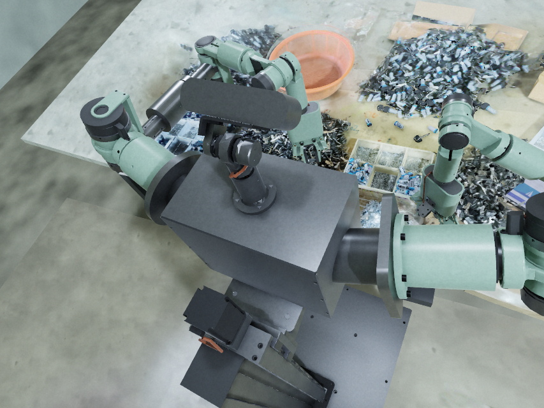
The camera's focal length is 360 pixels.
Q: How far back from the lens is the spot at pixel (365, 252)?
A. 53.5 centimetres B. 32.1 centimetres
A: A. 53.5 centimetres
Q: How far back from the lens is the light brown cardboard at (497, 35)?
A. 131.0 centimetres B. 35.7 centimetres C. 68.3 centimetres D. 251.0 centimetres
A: A. 131.0 centimetres
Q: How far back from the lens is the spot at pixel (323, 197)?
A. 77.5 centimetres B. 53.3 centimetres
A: B. 53.3 centimetres
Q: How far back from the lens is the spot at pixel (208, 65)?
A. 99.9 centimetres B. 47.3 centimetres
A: A. 99.9 centimetres
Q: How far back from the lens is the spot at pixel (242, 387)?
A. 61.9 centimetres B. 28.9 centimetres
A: A. 61.9 centimetres
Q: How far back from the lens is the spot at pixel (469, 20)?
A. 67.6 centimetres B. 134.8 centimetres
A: B. 134.8 centimetres
